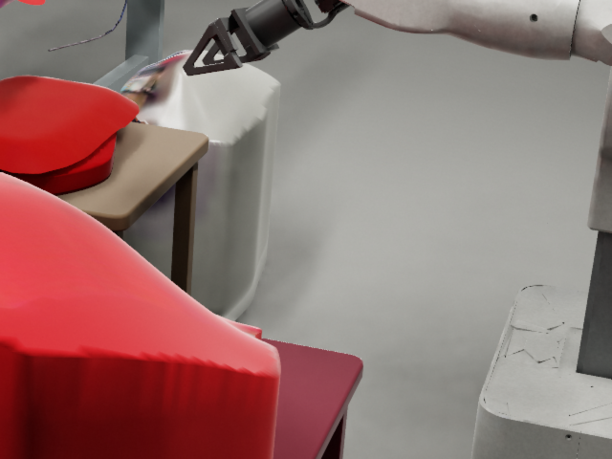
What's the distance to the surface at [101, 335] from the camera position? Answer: roughly 1.25 meters
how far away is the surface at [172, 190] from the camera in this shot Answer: roughly 2.86 meters
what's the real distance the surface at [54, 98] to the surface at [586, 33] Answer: roughly 0.82 meters
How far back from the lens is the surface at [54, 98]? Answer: roughly 2.33 meters
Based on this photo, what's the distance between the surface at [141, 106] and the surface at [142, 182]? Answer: roughly 0.65 meters
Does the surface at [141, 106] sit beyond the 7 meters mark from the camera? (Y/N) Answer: N
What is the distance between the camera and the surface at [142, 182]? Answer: roughly 2.23 meters
